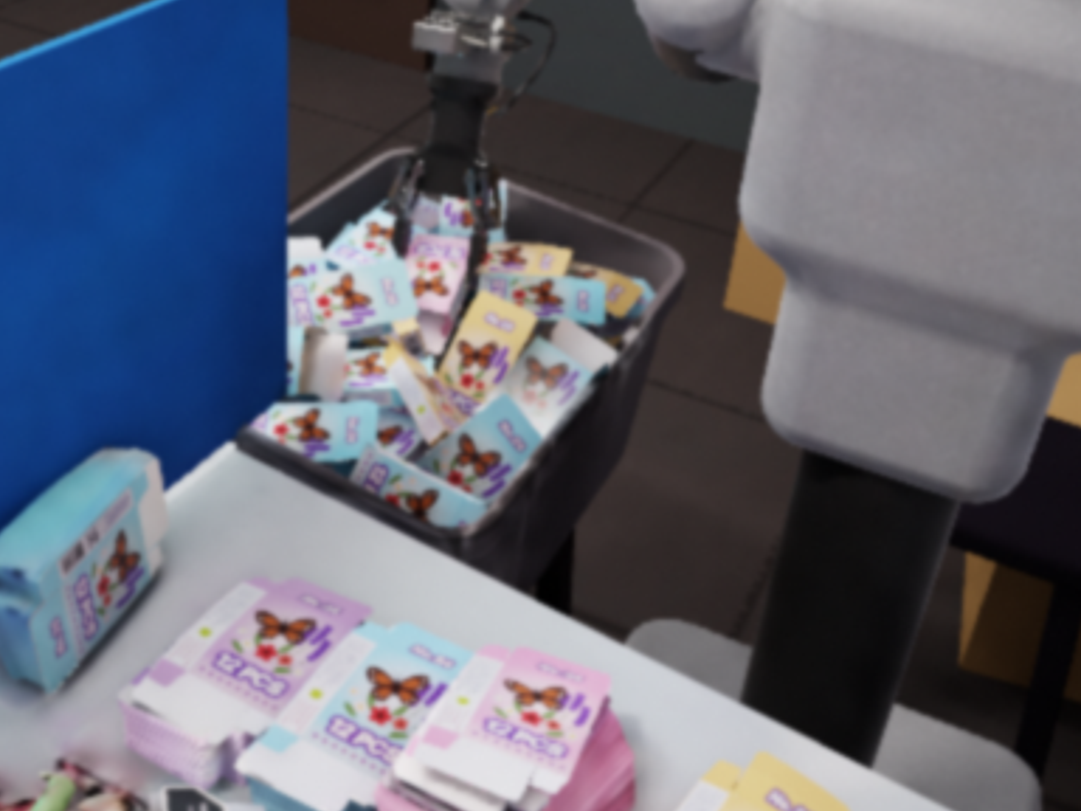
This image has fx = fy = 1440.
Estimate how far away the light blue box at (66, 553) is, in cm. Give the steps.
Actual size ≈ 10.0 cm
Opposite edges: (19, 514), (128, 605)
Size in the image = √((128 − 19)² + (605 − 514)²) = 142 px
Depth = focal length × actual size ÷ size in the image = 1440 × 10.0 ÷ 142 = 101.4 cm
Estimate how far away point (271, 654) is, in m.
0.899
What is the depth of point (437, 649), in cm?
91.9
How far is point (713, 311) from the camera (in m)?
2.786
